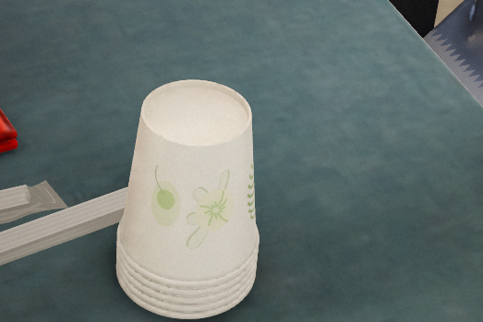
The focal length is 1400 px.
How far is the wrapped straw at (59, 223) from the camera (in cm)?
76.8
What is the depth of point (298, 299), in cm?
71.8
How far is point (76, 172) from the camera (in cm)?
77.8
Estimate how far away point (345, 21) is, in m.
0.93
